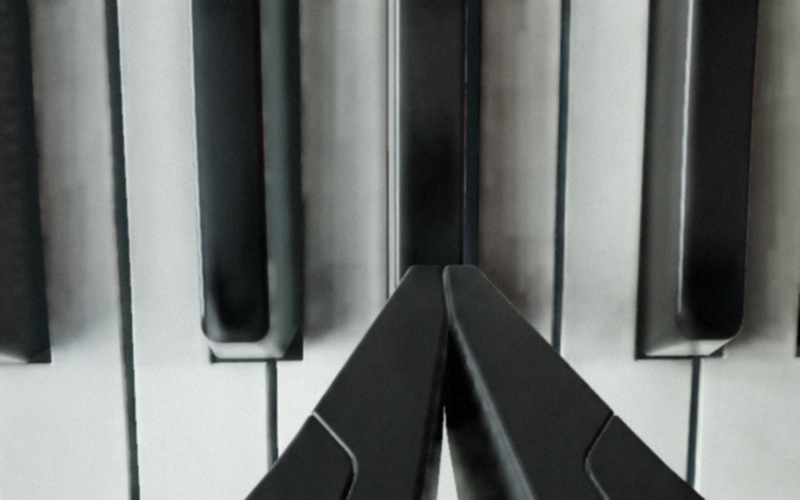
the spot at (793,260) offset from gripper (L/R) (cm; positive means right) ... 5.9
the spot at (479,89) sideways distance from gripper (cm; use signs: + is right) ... 0.7
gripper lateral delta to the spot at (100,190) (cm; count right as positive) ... -5.3
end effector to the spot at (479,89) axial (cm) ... 3.2
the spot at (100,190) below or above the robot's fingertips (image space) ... above
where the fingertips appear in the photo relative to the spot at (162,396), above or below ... above
